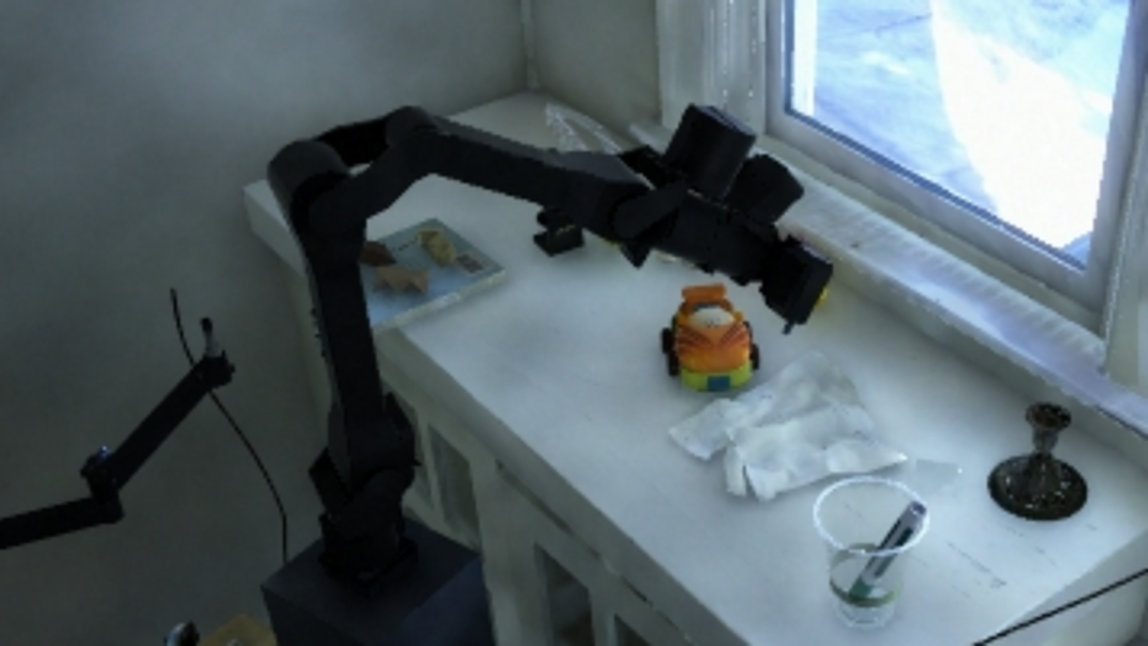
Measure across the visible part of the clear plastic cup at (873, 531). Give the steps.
Actual size ≈ 12.5 cm
Edges: (861, 475), (893, 616)
Size in the image = √((893 − 861)² + (616 − 475)²) = 145 px
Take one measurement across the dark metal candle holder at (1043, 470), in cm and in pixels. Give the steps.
Actual size ≈ 10.8 cm
Edges: (1037, 404), (1037, 519)
Size in the image = 519 − 404 = 115 px
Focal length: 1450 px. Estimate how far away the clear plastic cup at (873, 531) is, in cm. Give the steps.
Distance = focal length × actual size / size in the image = 1450 × 12.5 / 145 = 125.0 cm
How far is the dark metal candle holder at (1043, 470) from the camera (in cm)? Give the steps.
Distance = focal length × actual size / size in the image = 1450 × 10.8 / 115 = 136.2 cm
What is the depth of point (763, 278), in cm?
130.9
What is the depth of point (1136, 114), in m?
1.312
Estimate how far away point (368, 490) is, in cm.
121.3
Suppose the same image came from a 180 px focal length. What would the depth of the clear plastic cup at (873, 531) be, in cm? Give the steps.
Distance = focal length × actual size / size in the image = 180 × 12.5 / 145 = 15.5 cm
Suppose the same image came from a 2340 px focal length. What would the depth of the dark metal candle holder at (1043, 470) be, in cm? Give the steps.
Distance = focal length × actual size / size in the image = 2340 × 10.8 / 115 = 219.8 cm
